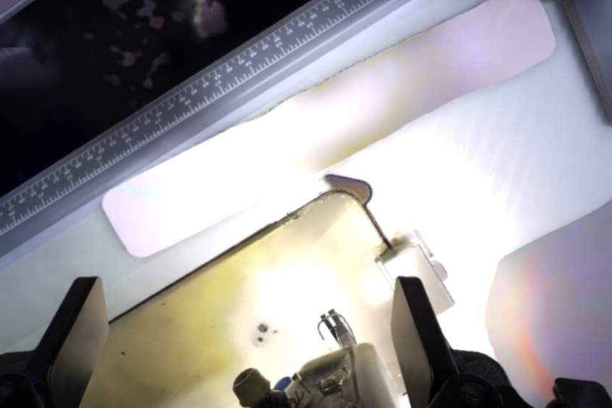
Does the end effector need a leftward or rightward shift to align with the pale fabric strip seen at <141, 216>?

Left

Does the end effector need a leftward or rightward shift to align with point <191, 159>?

Left

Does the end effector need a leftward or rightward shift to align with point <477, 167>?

Right

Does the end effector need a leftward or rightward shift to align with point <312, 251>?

Right

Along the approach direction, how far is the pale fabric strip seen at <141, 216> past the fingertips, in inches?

Around 7.6 inches

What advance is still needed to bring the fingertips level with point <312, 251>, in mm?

Around 192 millimetres

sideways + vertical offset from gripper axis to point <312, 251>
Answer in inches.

Right: 1.3 inches and down: 4.8 inches

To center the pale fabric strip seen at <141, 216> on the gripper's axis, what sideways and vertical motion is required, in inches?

Left: 3.5 inches and down: 3.6 inches

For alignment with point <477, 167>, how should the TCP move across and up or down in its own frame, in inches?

Right: 6.0 inches and down: 2.4 inches

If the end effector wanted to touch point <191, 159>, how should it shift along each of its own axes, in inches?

Left: 2.1 inches, down: 2.0 inches and forward: 7.9 inches

